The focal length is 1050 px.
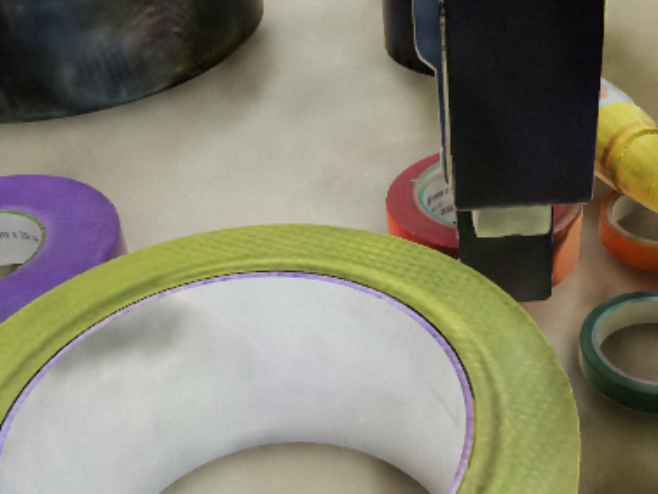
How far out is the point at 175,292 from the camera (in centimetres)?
20.6

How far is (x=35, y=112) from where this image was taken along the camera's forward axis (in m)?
0.371

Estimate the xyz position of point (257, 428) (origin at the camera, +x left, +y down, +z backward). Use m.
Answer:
(0.016, 0.040, -0.234)

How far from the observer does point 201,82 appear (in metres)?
0.385

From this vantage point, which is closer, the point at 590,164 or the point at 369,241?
the point at 590,164

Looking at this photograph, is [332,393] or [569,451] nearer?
[569,451]

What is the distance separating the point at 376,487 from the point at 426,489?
1.1 cm

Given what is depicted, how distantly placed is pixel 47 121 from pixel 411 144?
131 millimetres

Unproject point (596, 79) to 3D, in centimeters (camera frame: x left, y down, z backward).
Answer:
(-4.6, -2.9, -18.0)

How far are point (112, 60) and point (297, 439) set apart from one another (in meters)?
0.181

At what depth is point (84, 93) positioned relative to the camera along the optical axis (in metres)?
0.369

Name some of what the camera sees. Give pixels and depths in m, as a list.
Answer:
- yellow tape roll [271,351]: 0.220 m
- small orange tape roll [610,210]: 0.280 m

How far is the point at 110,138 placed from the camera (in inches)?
14.13

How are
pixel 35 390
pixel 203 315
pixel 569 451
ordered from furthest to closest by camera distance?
pixel 203 315, pixel 35 390, pixel 569 451

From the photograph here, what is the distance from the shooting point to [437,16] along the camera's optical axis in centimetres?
21.3

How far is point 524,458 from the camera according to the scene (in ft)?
0.534

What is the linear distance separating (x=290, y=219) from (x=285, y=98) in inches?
2.93

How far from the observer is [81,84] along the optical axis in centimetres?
36.7
